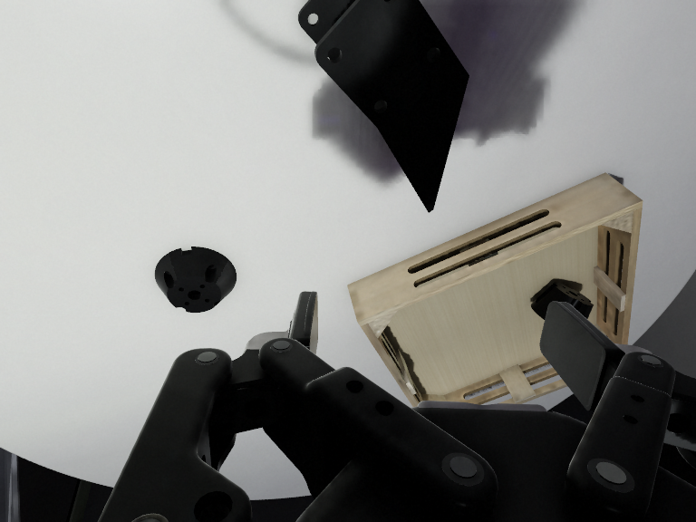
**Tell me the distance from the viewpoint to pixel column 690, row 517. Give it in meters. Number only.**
0.072

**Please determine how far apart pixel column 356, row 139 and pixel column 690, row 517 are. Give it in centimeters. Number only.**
30.9

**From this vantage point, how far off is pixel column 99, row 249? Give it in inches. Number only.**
14.2

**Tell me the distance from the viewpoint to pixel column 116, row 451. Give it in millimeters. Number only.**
565

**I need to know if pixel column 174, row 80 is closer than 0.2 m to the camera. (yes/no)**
no

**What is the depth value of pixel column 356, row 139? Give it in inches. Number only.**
13.4

